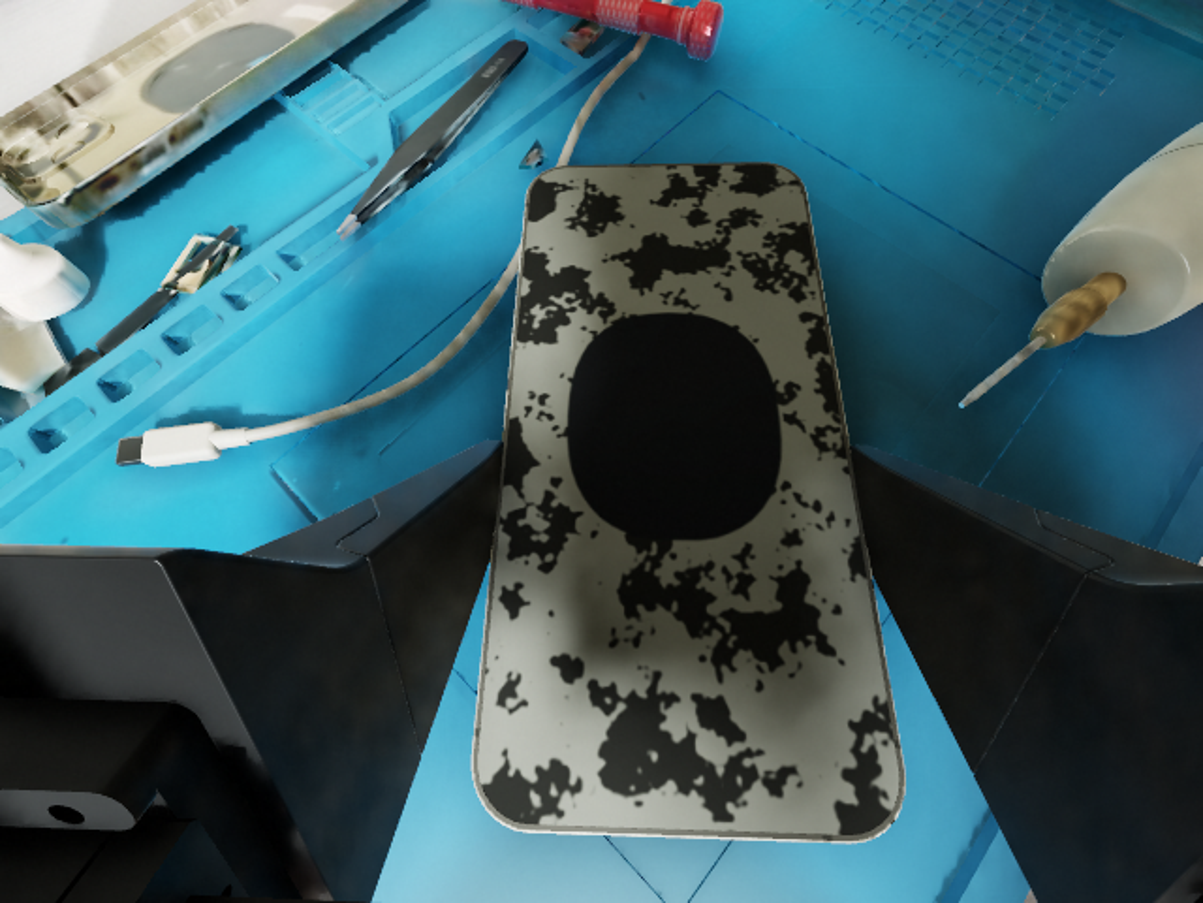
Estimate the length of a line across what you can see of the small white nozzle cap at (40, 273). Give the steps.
True size ≈ 2.1 cm
Edges: (29, 321), (48, 246)
Size in pixels = √((48 - 29)² + (321 - 246)²) = 77 px
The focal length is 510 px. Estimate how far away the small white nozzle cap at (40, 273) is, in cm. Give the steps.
Distance from the camera = focal length × true size / size in pixels = 510 × 2.1 / 77 = 13.9 cm
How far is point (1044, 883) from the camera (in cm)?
6.3
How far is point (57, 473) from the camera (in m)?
0.126
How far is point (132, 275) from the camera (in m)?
0.151
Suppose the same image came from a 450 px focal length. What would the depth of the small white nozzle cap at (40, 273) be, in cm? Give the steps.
Distance from the camera = focal length × true size / size in pixels = 450 × 2.1 / 77 = 12.3 cm
